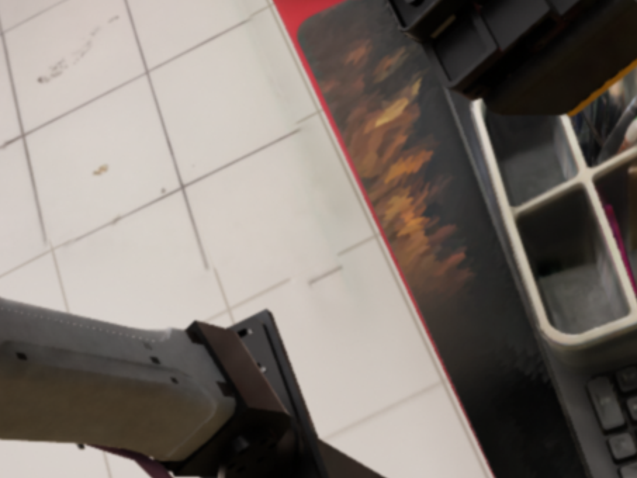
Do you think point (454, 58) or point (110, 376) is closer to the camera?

Between point (454, 58) and point (110, 376), the one that comes first in depth is point (454, 58).

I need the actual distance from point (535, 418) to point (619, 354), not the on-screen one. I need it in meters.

The 3D distance between point (535, 418) and point (619, 354) comes to 0.089 metres.

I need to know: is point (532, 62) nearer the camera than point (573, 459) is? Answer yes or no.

Yes.

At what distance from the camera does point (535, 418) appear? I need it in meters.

From the lens, point (535, 418) is about 0.586 metres away.

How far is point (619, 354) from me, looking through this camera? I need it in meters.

The depth at point (619, 354) is 0.523 metres.

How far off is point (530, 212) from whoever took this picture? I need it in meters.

Looking through the camera, point (530, 212) is about 0.535 metres away.

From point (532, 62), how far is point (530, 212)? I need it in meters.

From point (532, 62) to point (530, 212) it is 0.249 metres.

